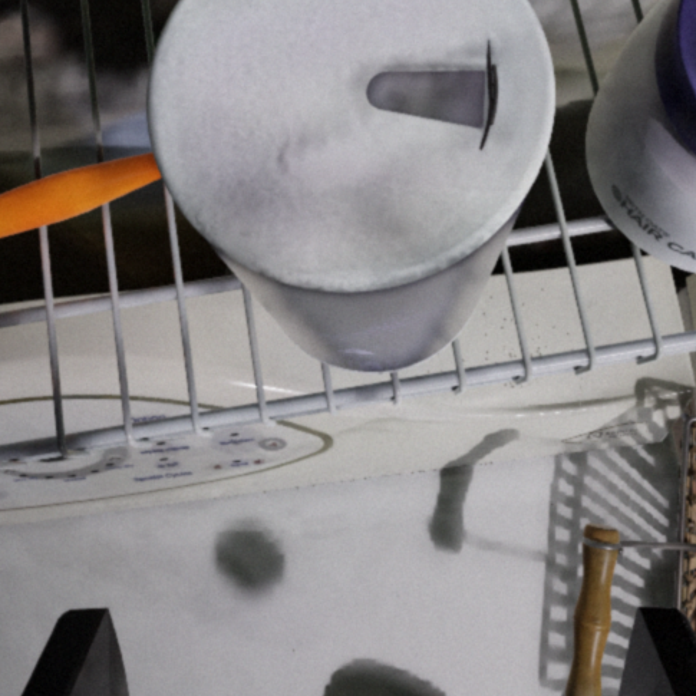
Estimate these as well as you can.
The z-distance from the camera to pixel (593, 535) is 43 cm.
Seen from the camera, the canister at (382, 98) lies at a depth of 15 cm.
The camera sees the orange plastic utensil at (6, 218) at a depth of 28 cm.
Given pixel (635, 73) and pixel (145, 280), the farther one from the lens is pixel (145, 280).
Between pixel (515, 3) and pixel (557, 482), the one that lies farther from the camera is pixel (557, 482).
Taking depth into account, the canister at (382, 98) and pixel (424, 530) are 47 cm apart.
Looking through the camera, pixel (424, 530) is about 57 cm away.
